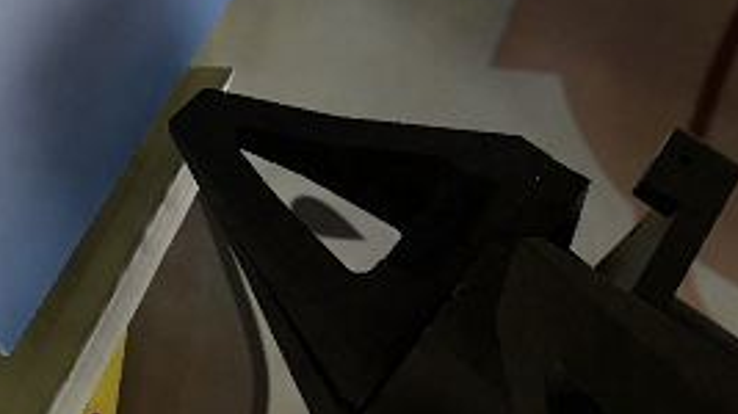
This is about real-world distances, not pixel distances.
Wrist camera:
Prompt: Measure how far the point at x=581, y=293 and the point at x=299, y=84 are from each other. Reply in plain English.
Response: It's about 264 mm.

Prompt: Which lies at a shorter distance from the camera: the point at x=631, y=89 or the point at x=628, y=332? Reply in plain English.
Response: The closer one is the point at x=628, y=332.

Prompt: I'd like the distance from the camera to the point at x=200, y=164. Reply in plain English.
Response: About 214 mm.

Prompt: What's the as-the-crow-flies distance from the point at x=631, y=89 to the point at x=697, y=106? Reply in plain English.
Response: approx 18 mm

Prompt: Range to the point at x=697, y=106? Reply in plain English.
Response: Estimated at 302 mm.

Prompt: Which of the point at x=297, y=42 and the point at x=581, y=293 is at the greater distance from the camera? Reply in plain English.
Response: The point at x=297, y=42 is the farther one.

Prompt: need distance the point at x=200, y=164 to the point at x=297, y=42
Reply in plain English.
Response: Just about 144 mm.

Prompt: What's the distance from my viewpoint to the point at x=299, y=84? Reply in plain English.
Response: About 359 mm from the camera.

